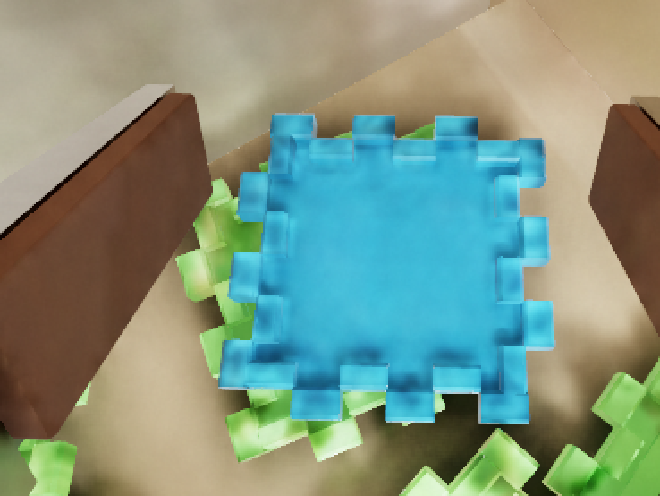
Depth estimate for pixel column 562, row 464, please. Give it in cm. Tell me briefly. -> Relative to the camera, pixel column 562, row 464 sits at a depth of 8.2 cm.
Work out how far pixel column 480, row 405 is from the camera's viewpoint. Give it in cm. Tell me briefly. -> In this image, the depth of pixel column 480, row 405 is roughly 8.3 cm.
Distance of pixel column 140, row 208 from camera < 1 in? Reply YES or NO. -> NO
